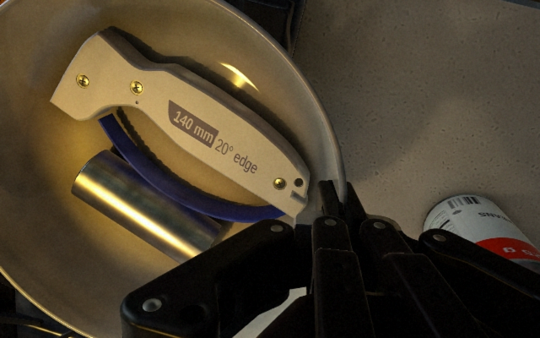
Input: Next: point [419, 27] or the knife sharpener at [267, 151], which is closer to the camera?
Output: knife sharpener at [267, 151]
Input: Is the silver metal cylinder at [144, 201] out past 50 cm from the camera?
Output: nope
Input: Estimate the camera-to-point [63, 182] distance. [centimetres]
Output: 22.2
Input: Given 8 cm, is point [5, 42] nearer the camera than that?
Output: nope
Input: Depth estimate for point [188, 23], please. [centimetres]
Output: 18.3
